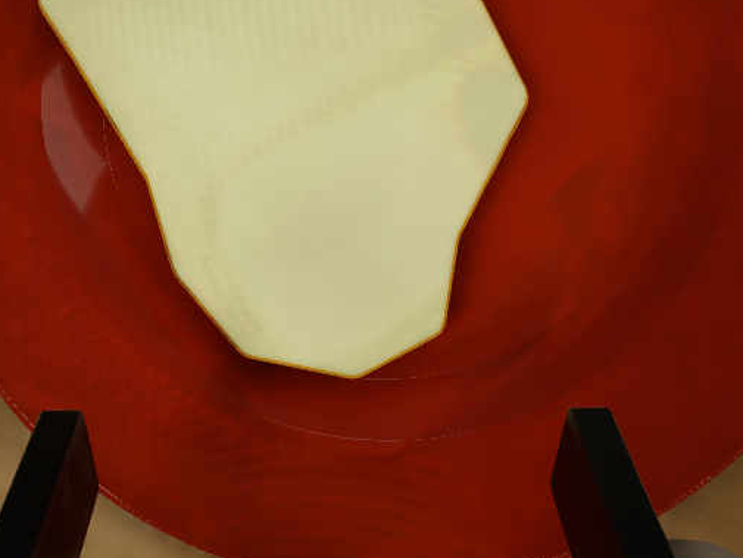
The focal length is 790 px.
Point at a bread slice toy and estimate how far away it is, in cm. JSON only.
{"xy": [309, 61], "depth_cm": 19.2}
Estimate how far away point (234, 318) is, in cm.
19.2
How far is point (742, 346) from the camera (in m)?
0.198
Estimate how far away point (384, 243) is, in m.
0.192
